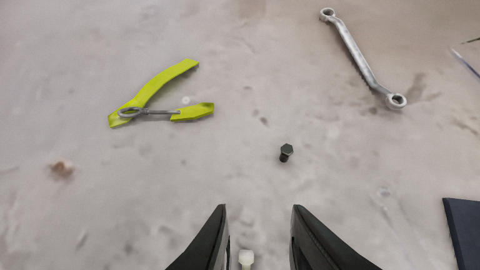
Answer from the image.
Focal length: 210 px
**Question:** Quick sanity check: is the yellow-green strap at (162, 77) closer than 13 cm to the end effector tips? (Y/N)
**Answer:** N

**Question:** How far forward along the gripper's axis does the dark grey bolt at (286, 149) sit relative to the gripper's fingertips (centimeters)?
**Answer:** Approximately 9.5 cm.

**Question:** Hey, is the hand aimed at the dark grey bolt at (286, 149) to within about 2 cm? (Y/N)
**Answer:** N

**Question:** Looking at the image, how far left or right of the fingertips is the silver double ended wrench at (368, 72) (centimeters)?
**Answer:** 13.6 cm to the right to line up with the silver double ended wrench at (368, 72).

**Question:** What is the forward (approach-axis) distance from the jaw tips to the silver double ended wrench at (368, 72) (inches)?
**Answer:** The silver double ended wrench at (368, 72) is 7.0 in ahead.

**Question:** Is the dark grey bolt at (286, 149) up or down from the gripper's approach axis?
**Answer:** In the end effector's frame, pointing straight at the dark grey bolt at (286, 149) requires the gripper to move down.

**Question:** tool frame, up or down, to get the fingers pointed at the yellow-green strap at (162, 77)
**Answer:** For pointing at the yellow-green strap at (162, 77), the required vertical shift in the gripper's frame is up.

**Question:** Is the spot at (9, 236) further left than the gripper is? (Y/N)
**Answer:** Y

